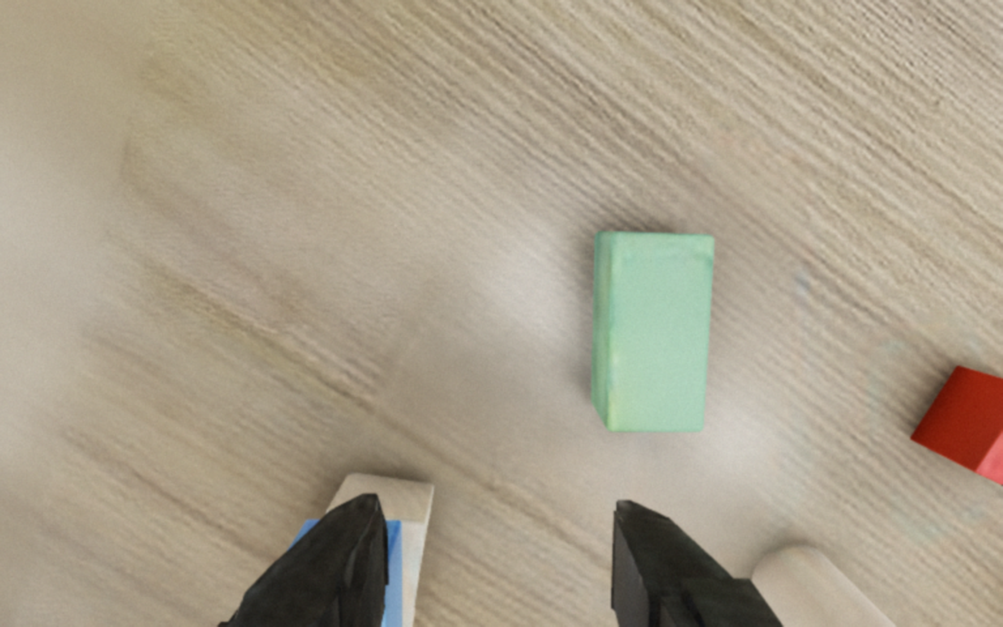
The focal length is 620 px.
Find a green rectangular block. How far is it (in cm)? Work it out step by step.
Pixel: (671, 273)
Opposite edges: (649, 432), (654, 232)
Size in the image = sqrt((654 - 649)^2 + (432 - 232)^2) = 200 px
Actual size: about 5.7 cm
Depth = focal length * actual size / size in the image = 620 * 5.7 / 200 = 17.7 cm
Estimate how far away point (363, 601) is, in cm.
11.0
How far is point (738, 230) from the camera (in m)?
0.203
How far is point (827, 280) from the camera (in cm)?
20.5
